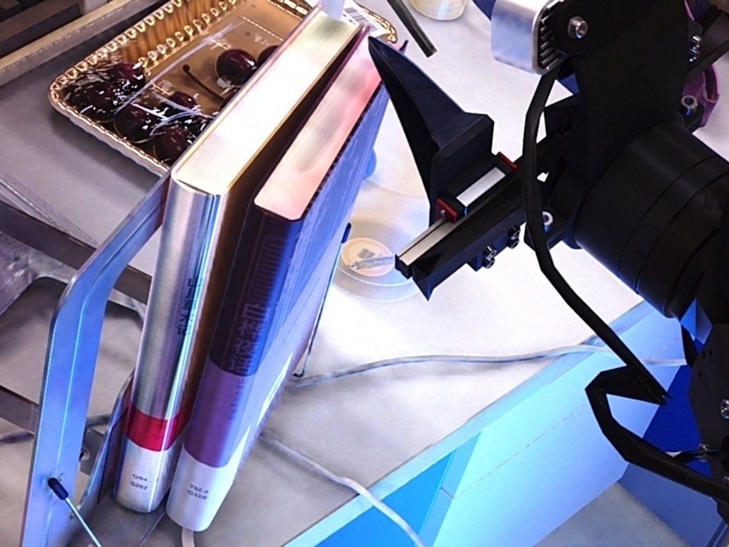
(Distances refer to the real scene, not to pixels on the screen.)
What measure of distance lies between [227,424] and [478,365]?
25.2cm

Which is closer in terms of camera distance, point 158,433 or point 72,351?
point 72,351

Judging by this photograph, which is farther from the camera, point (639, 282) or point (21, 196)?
point (21, 196)

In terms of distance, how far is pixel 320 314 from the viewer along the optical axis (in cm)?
89.8

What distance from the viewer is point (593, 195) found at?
0.592 meters

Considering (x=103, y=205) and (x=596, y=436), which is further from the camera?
(x=596, y=436)

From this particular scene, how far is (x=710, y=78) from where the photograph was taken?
47.23 inches

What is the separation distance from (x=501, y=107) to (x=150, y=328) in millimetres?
488

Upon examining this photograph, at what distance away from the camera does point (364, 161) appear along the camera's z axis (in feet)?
2.661

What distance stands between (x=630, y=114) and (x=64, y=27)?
57.6 centimetres

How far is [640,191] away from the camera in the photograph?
0.583 m

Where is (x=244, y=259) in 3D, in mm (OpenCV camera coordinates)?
(-49, -6, 692)

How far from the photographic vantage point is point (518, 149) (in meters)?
1.130

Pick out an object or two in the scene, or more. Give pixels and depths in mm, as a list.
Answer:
- book (270, 332): 727 mm
- cable (321, 470): 880 mm

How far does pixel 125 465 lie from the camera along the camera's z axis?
31.41 inches

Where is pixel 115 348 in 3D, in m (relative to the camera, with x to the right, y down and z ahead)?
(-0.137, 0.041, 0.922)

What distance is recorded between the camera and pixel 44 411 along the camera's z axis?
2.173ft

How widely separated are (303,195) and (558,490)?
108.9cm
